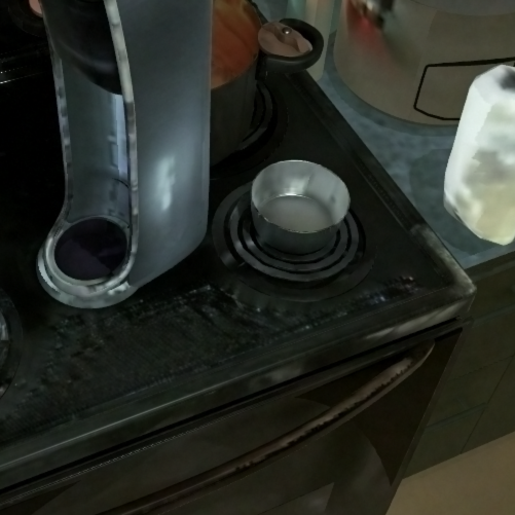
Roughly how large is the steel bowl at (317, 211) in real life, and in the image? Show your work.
Real size: about 11.1 cm
Edges: (250, 207), (349, 207)
Size in pixels = 349 - 250 = 99 px
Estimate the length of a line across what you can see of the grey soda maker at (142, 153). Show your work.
Real size: about 15.0 cm
Edges: (62, 153), (209, 154)
Size in pixels = sqrt((209 - 62)^2 + (154 - 153)^2) = 147 px
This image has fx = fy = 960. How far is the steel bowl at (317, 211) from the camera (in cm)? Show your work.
Depth = focal length * real size / size in pixels = 960 * 11.1 / 99 = 107.6 cm
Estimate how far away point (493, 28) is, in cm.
113.0
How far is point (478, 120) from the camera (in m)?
1.028
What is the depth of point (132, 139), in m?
0.870
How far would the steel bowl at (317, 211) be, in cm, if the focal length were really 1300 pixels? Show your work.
Depth = focal length * real size / size in pixels = 1300 * 11.1 / 99 = 145.8 cm
